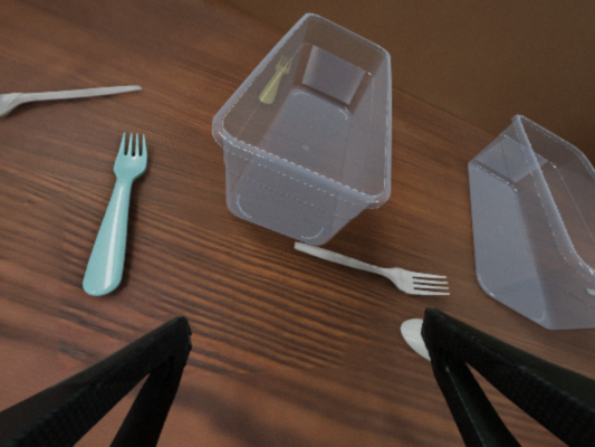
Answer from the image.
**Give the depth of the clear plastic container at (291, 111) relative to the camera.**
34.4 cm.

**How far from the surface at (57, 314) is the white fork at (400, 278)?**
28.3 cm.

**Distance of the surface at (397, 243) from camera < 40 cm? (yes/no)**
Yes.

**How far apart, point to point, are the clear plastic container at (291, 111) and the surface at (28, 230)?**
31.7 cm.

**how far past the surface at (582, 333) is the surface at (394, 114), depth-wise**
16.6 cm.

